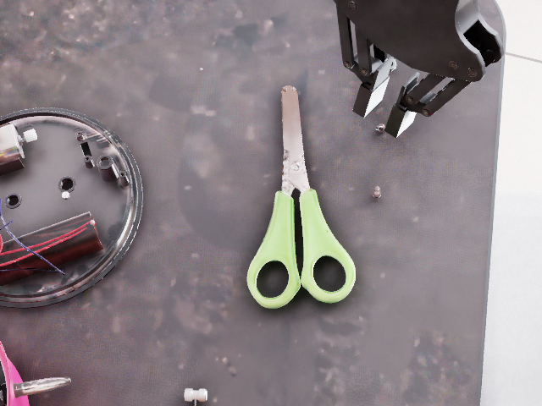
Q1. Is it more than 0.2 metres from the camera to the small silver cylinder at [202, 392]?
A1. Yep.

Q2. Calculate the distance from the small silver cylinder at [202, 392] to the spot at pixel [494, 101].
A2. 0.229 metres.

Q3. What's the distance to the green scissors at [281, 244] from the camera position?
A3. 0.586 metres.

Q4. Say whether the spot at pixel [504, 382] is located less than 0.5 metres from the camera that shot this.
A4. Nope.

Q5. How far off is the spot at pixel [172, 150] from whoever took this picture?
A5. 0.620 metres.

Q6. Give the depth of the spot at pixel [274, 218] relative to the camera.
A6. 0.592 metres.

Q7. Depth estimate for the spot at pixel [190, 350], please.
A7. 0.573 metres.

